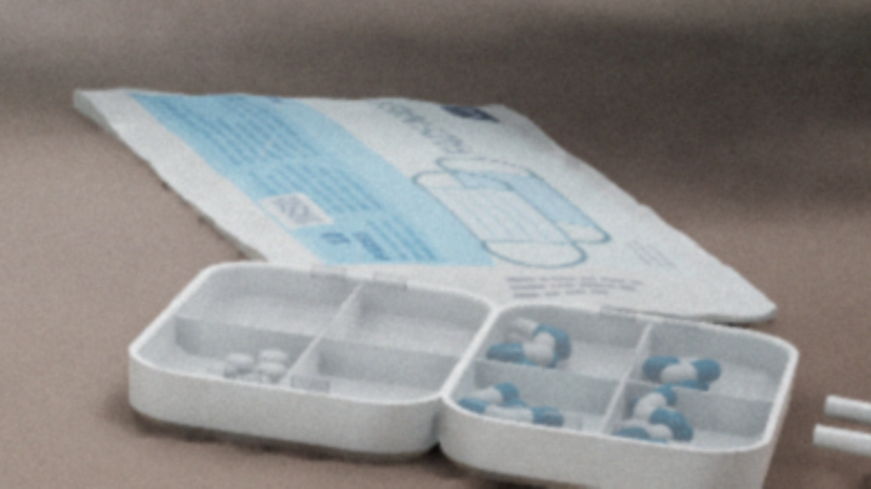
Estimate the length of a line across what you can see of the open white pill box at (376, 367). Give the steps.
Actual span ~ 16.3 cm
Edges: (142, 334), (781, 425)
Span in pixels = sqrt((781 - 142)**2 + (425 - 334)**2) = 645 px
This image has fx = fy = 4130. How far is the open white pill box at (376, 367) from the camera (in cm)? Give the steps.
Depth = focal length * actual span / span in pixels = 4130 * 16.3 / 645 = 104.4 cm
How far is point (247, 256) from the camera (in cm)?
120.1
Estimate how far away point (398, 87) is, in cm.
143.4
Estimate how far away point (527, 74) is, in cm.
147.0
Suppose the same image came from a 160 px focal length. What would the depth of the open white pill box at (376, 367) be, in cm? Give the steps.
Depth = focal length * actual span / span in pixels = 160 * 16.3 / 645 = 4.0 cm
